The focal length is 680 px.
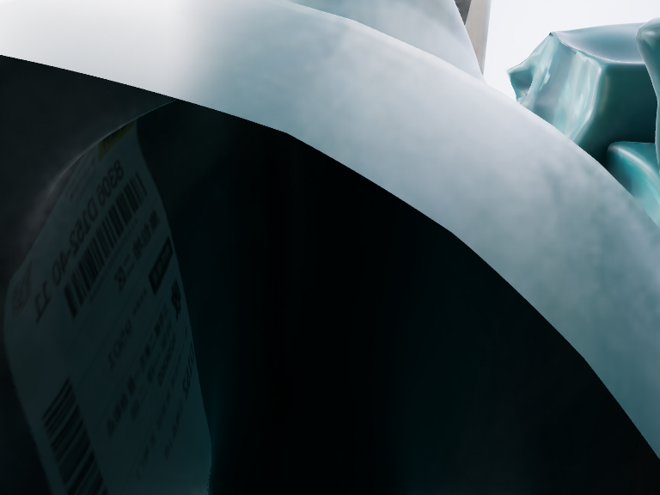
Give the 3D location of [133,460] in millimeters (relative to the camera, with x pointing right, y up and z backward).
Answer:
(-38, -42, -133)

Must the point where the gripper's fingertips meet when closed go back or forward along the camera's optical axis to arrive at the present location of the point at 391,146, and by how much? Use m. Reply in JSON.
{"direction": "back", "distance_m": 0.047}

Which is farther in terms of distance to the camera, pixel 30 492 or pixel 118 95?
pixel 30 492

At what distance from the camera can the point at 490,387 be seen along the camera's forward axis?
12.9 cm

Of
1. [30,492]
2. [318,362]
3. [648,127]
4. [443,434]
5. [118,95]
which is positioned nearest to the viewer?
[118,95]

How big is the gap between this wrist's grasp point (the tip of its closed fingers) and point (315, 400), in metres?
0.213

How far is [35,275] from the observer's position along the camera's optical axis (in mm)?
96

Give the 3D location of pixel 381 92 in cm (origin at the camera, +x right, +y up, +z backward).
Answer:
(0.2, 0.6, -2.5)

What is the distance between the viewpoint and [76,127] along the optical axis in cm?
6.5

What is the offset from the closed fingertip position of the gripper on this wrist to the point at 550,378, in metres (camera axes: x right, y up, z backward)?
(0.035, -0.004, -0.038)

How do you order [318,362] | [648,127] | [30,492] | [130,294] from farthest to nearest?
[648,127], [318,362], [130,294], [30,492]

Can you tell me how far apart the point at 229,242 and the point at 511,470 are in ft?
0.442

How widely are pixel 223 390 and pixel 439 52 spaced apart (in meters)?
0.162

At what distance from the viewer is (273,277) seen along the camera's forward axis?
265 millimetres

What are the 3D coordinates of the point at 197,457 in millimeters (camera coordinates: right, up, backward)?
(-34, -54, -176)

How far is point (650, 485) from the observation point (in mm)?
65

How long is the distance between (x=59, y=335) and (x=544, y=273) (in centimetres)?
10.3

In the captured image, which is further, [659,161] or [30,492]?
[659,161]

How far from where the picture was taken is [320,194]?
25.0 centimetres

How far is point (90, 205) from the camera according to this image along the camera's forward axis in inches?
5.00

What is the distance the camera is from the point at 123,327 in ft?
0.447

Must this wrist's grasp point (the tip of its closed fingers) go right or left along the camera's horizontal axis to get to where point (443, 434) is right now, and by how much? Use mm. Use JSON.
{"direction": "right", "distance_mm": 28}

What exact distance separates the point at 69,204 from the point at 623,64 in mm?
525

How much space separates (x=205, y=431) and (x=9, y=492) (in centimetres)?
9.8

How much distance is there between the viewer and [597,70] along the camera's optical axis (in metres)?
0.544

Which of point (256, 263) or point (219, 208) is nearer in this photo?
point (219, 208)

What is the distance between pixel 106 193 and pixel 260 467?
0.154 m
